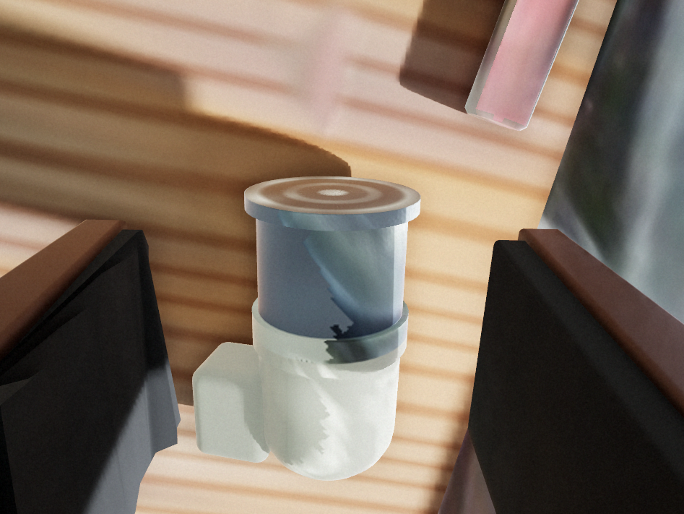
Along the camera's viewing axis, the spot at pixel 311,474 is 8.0 cm out.
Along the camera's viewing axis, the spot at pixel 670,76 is 6.8 cm out.
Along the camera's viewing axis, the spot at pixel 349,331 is 7.2 cm out.
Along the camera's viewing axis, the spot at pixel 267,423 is 8.2 cm out.
